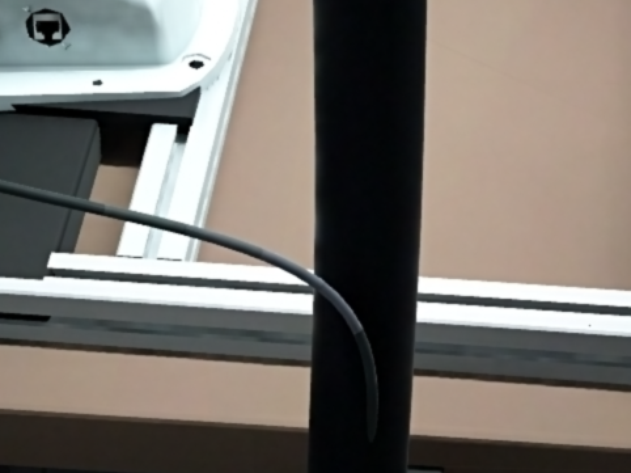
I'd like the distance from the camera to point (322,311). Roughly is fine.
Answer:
45 inches
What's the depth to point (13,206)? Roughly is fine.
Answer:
56 inches
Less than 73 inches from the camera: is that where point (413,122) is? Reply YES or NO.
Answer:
YES
